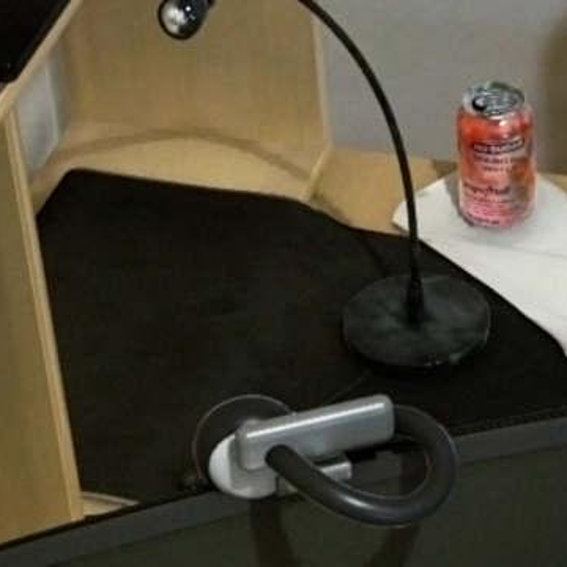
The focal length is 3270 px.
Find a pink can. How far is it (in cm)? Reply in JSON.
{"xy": [481, 114], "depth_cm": 275.2}
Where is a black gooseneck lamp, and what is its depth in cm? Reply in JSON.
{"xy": [416, 317], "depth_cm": 268.5}
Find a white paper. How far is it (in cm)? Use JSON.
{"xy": [559, 289], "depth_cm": 273.9}
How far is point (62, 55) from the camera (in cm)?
303.3
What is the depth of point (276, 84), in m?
2.871
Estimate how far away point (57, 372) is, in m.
2.339
